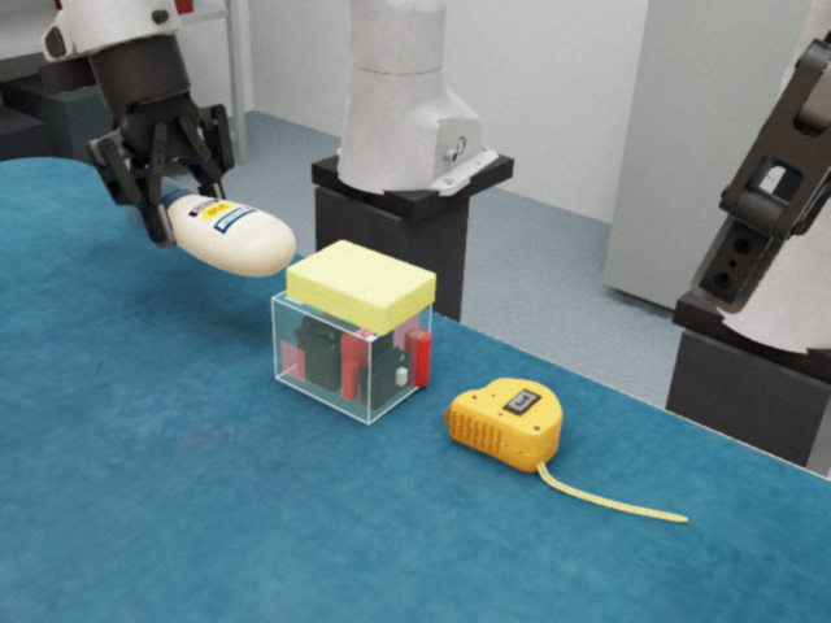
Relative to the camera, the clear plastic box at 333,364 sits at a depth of 69 cm.
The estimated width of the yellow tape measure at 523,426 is 8 cm.
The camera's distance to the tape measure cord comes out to 62 cm.
